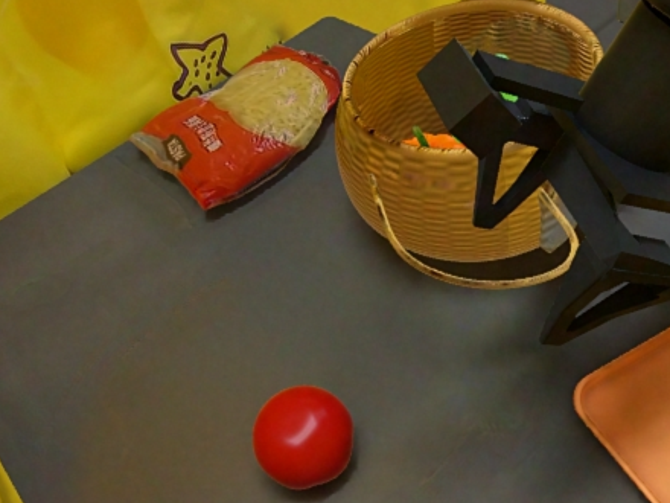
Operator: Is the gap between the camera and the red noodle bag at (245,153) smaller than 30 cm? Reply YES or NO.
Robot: NO
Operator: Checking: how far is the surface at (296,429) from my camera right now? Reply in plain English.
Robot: Its depth is about 45.0 cm.
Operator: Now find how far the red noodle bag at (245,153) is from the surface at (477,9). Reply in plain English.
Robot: They're about 26.6 cm apart.
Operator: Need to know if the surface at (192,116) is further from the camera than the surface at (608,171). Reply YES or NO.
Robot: YES
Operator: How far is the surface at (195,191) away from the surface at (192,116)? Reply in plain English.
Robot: I'd say 10.6 cm.
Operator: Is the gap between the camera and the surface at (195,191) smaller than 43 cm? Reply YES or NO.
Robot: NO
